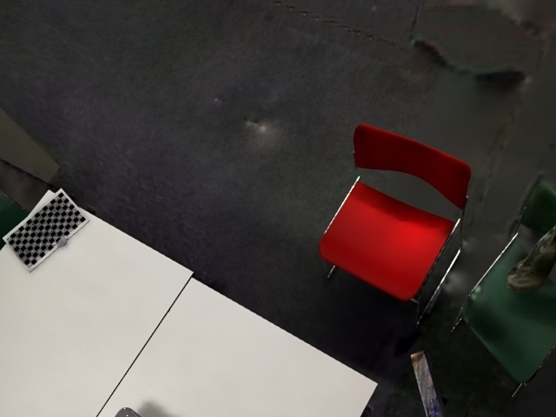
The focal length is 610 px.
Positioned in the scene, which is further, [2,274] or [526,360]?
[2,274]

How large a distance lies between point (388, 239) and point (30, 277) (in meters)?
1.39

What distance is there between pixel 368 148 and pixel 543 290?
832mm

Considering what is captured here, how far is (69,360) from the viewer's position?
213.1 cm

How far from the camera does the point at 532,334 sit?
2127mm

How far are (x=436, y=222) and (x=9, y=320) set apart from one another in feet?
5.46

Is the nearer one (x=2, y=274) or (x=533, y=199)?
(x=533, y=199)

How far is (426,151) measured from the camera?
2.21 meters

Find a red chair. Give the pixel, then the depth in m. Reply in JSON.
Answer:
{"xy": [379, 251], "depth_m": 2.400}

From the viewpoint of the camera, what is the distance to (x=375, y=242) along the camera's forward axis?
2420 mm

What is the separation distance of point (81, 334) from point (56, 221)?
1.594 ft

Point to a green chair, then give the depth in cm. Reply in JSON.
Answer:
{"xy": [517, 283], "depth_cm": 210.0}

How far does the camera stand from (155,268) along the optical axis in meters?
2.23

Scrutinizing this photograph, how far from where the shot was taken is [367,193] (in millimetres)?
2522

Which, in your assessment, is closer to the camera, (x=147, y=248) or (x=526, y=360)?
(x=526, y=360)

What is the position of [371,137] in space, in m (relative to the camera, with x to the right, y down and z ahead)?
(0.353, -0.267, 2.306)

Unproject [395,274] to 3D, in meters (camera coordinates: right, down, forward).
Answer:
(0.456, 0.257, 2.345)

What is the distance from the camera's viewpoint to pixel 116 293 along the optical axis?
2.21 m

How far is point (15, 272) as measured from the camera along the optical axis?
7.655 ft
